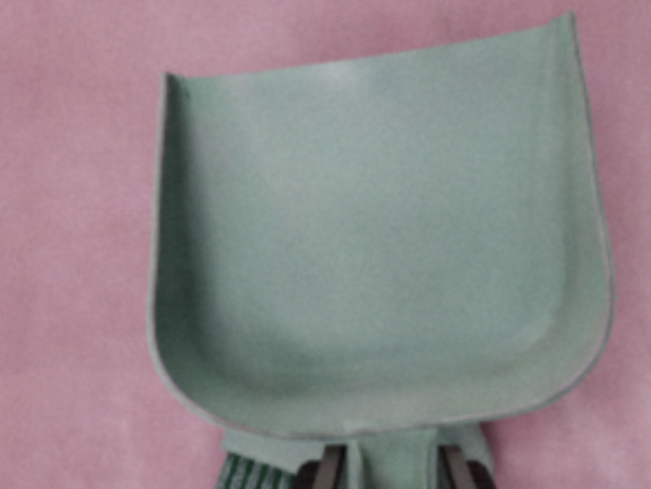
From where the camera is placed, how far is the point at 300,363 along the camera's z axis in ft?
0.690

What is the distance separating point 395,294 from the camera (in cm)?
20.7

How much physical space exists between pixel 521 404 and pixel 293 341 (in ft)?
0.259

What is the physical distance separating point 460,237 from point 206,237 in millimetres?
87

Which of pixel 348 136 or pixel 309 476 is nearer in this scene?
pixel 309 476

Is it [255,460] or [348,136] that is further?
[255,460]

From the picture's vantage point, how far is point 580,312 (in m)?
0.187

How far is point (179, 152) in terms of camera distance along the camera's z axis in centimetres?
20.7

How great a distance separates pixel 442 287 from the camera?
0.205 meters

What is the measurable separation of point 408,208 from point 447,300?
34mm

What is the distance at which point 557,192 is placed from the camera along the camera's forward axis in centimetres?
19.7

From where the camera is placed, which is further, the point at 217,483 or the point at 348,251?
the point at 217,483

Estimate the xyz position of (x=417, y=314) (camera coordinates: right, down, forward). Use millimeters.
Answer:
(32, 24, 206)

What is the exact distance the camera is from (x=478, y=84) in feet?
0.661

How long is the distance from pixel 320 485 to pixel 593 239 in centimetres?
10.8

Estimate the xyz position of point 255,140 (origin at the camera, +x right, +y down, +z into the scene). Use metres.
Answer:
(-0.023, -0.035, 0.209)

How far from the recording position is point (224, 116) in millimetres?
210
